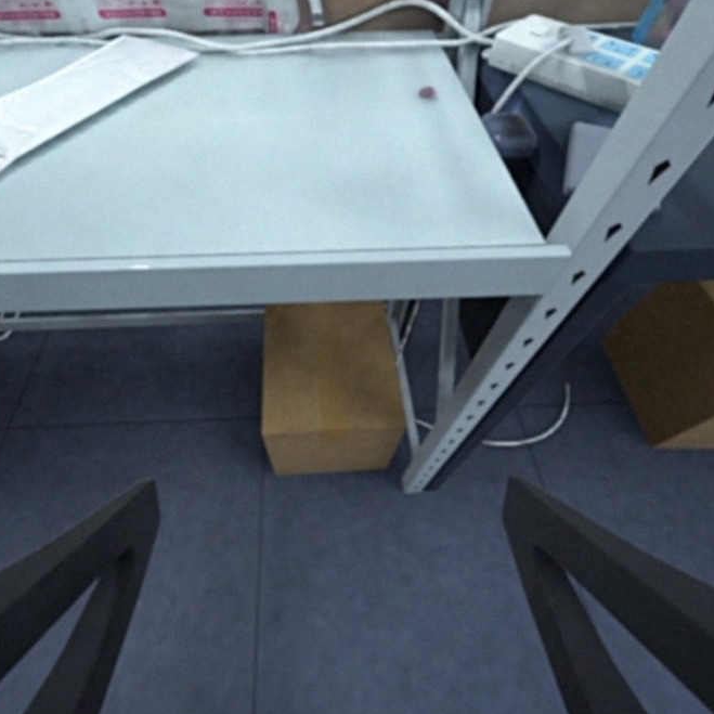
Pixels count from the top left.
Q1. depth of the surface at (174, 483)
Tell me briefly.
A1. Estimated at 0.958 m.

Q2. Let me know the depth of the white cables at pixel (274, 42). Tell me briefly.
A2. Looks like 0.442 m.

Q3. What's the z-distance of the surface at (585, 251) from the camera? Tell me briefly.
A3. Depth: 0.314 m.

Q4. Tell me how far into the scene the surface at (233, 70) sits, measured from the camera. Tell me briefly.
A4. Looks like 0.417 m.

Q5. Tell me how far into the scene the surface at (524, 489) sits, measured from the camera. Tell me briefly.
A5. Close to 0.105 m.

Q6. what is distance of the surface at (75, 143) to the camera
Tell me briefly.
A6. Close to 0.335 m.

Q7. Work out how far the surface at (306, 132) is from the camera's viewpoint. Answer in a sentence.
A7. I'd say 0.365 m.

